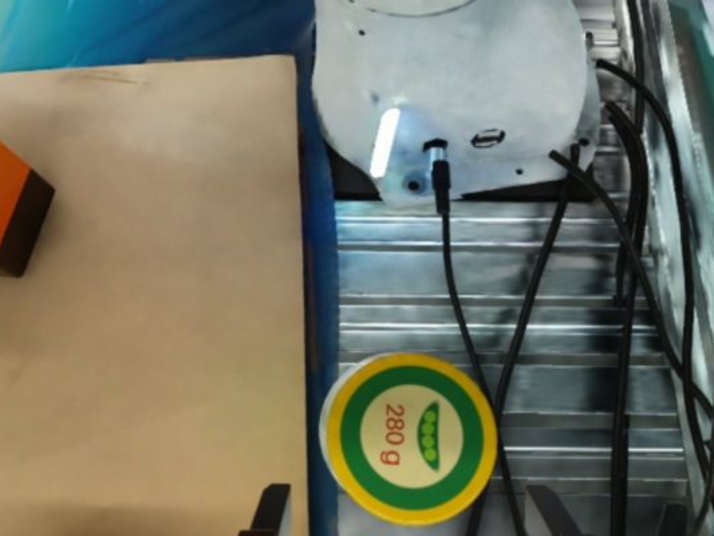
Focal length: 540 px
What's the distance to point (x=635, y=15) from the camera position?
0.408 meters
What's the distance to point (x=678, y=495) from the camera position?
0.336 meters
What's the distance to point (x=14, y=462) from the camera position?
0.336 meters
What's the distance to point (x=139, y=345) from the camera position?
0.357 meters
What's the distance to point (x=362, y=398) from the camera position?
0.228 meters
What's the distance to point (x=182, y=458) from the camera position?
0.332 meters
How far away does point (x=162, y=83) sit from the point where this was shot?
0.426 meters
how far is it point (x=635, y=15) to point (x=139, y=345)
0.433 meters
